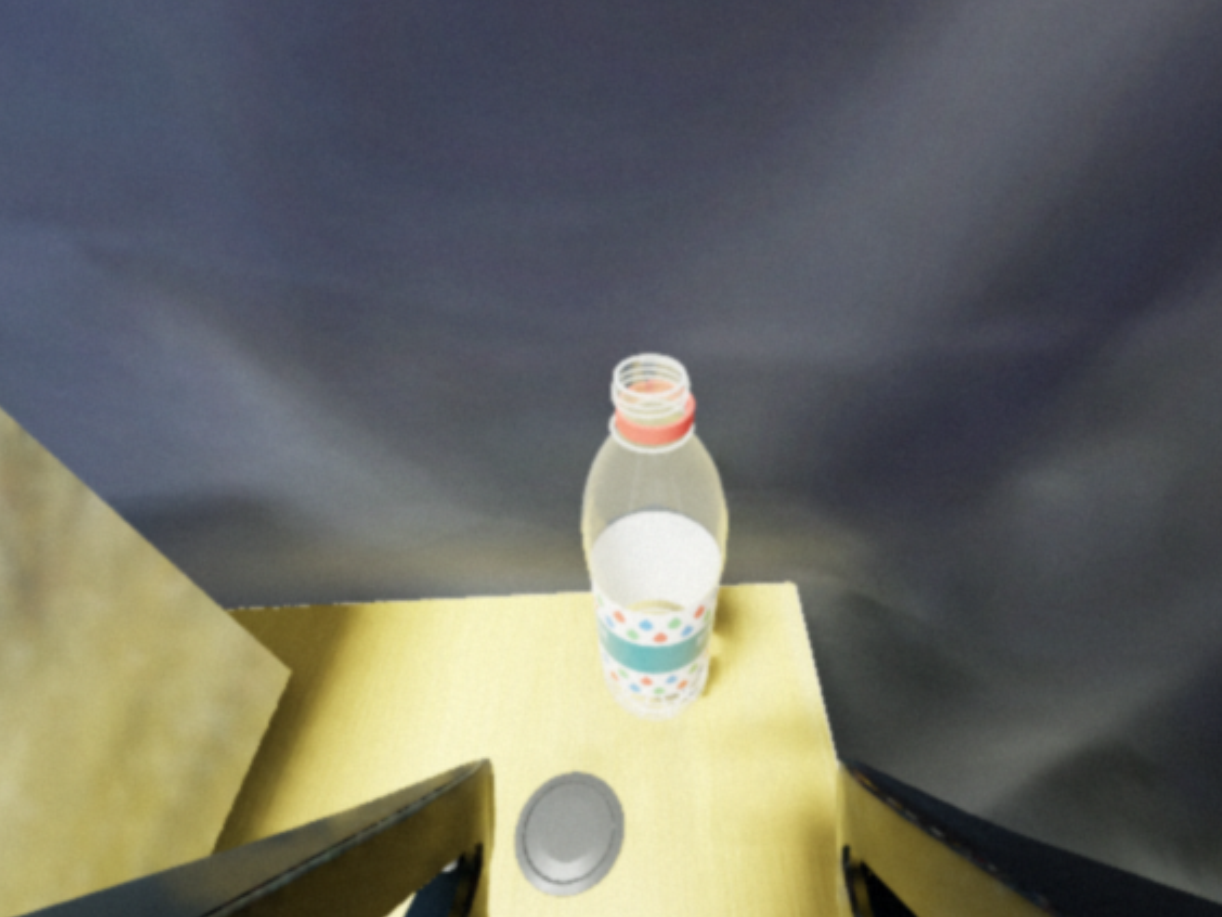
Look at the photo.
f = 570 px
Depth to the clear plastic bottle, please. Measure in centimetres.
Looking through the camera, the clear plastic bottle is about 23.2 centimetres away.
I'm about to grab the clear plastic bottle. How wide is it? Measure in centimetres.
The width across the clear plastic bottle works out to 6.0 centimetres.
